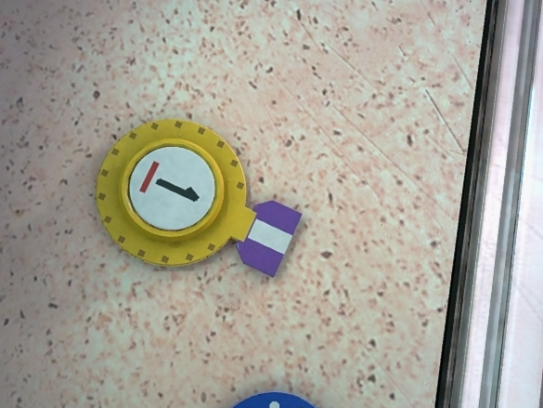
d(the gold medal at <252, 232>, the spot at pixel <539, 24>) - 0.193 meters
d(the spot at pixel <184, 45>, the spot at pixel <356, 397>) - 0.194 meters
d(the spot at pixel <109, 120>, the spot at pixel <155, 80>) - 0.030 meters
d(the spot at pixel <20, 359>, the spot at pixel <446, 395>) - 0.210 meters
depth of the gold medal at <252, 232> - 0.387 meters
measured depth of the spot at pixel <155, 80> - 0.401 meters
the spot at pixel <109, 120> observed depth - 0.395 meters
